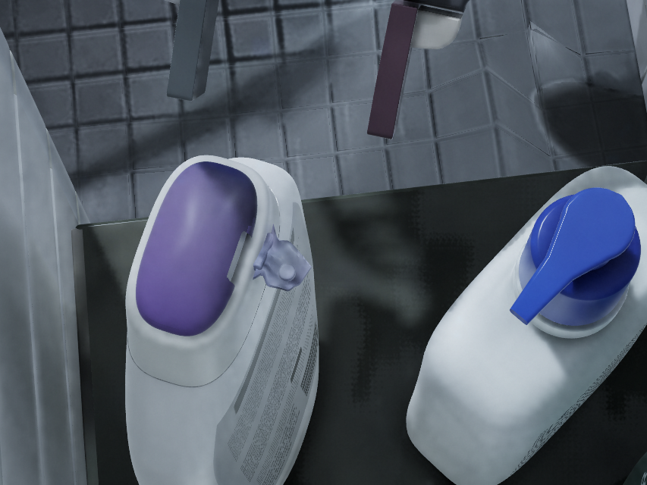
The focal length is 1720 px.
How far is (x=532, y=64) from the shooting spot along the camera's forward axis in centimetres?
168.4

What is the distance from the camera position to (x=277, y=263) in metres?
0.428

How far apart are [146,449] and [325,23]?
125.8cm

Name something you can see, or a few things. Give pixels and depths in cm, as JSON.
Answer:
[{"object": "white bottle", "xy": [221, 420], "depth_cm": 46.4}]

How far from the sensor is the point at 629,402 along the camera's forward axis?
25.15 inches

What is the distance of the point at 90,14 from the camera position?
66.90 inches

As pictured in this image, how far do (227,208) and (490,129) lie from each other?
4.133 feet

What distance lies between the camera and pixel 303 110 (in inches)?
65.71

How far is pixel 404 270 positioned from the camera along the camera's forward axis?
2.144 ft

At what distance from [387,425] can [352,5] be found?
43.64 inches

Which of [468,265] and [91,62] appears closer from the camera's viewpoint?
[468,265]

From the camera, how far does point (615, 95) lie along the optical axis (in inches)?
65.92

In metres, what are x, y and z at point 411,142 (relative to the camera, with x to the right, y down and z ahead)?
(0.085, -0.096, 1.659)

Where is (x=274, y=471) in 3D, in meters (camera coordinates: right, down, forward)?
(-0.017, 0.079, 0.595)

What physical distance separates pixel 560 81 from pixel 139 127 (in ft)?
1.352

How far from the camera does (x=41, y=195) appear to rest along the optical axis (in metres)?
0.595

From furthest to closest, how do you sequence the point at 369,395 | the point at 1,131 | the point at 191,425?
the point at 369,395, the point at 1,131, the point at 191,425

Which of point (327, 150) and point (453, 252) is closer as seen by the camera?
point (453, 252)
